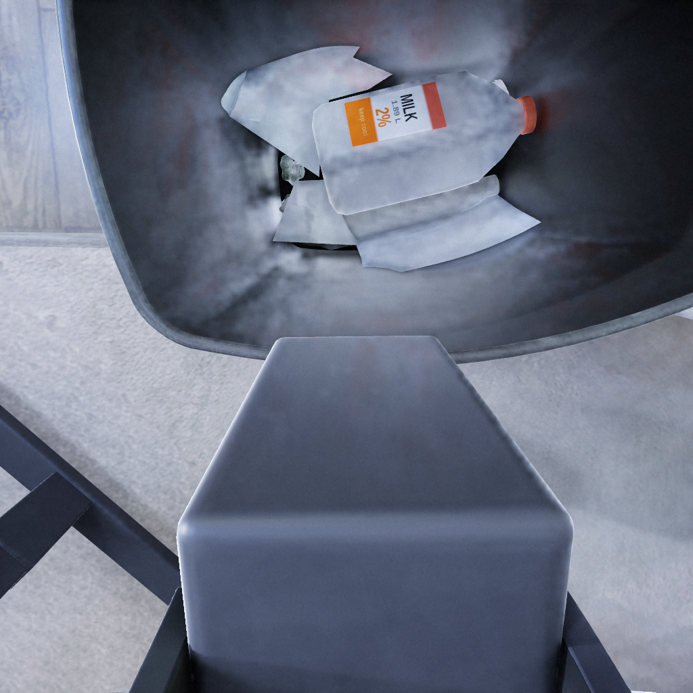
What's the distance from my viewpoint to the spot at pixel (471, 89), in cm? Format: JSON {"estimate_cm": 54.7}
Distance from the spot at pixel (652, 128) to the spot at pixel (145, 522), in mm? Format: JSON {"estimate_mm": 980}
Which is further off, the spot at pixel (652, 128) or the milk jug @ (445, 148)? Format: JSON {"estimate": "milk jug @ (445, 148)"}
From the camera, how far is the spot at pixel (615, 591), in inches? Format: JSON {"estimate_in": 39.5}
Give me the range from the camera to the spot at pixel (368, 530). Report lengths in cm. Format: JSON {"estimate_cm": 9.1}
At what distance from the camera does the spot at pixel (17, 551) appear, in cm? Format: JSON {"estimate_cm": 69.3}
